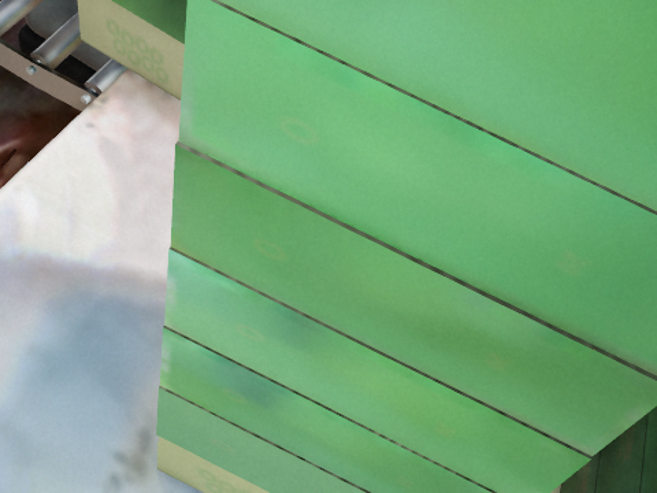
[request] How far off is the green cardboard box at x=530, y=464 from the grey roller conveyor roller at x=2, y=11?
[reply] 31.6 inches
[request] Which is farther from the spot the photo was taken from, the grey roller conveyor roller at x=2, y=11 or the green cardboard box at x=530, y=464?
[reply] the grey roller conveyor roller
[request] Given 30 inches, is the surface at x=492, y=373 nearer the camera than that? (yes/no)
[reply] yes
